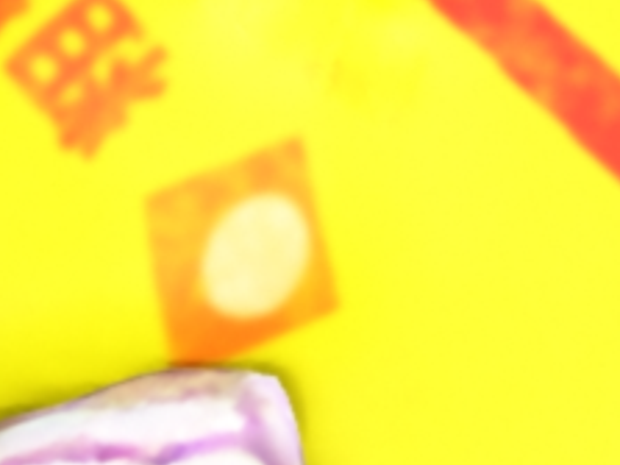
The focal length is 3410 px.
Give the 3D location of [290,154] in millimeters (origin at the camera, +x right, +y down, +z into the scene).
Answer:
(-4, -17, 767)

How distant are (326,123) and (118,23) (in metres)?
0.05

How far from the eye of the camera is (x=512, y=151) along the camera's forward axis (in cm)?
76.5

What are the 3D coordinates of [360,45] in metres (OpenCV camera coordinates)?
(0.011, -0.042, 0.770)

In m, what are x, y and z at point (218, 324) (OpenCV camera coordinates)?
(-0.020, 0.020, 0.759)

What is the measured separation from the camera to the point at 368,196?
765 millimetres

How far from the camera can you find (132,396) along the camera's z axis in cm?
74.9

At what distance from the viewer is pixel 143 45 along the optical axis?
0.77m

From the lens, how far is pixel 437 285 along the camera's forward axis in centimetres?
76.0

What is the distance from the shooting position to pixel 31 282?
2.500ft

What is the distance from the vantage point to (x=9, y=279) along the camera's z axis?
2.500ft

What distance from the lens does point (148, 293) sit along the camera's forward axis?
0.76 meters

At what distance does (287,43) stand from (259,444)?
94 mm

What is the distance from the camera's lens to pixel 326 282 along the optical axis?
0.76 metres
